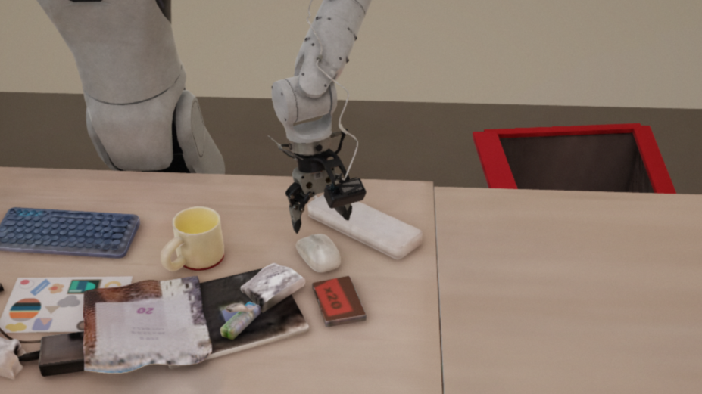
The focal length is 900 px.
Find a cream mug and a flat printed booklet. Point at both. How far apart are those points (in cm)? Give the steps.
Cream mug: pixel (204, 251), depth ≈ 171.5 cm
Flat printed booklet: pixel (175, 336), depth ≈ 157.1 cm
Offset in the image plane ≈ 15.8 cm
Depth offset = 171.5 - 157.1 = 14.4 cm
Total distance = sqrt(offset in the image plane^2 + depth offset^2) = sqrt(15.8^2 + 14.4^2) = 21.4 cm
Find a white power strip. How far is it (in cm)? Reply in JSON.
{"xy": [403, 235], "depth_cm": 177.2}
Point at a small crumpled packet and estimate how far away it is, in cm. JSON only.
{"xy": [9, 366], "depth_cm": 152.6}
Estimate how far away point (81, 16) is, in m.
1.761
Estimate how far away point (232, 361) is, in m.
1.557
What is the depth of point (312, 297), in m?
1.681
